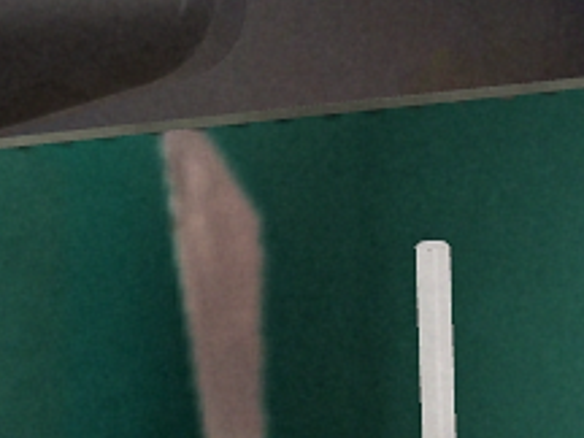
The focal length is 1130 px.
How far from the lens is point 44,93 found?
2.310ft

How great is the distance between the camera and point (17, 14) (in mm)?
696

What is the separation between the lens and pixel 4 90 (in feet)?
2.308

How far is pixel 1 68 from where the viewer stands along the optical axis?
702 mm

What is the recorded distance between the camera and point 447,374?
6.08 inches
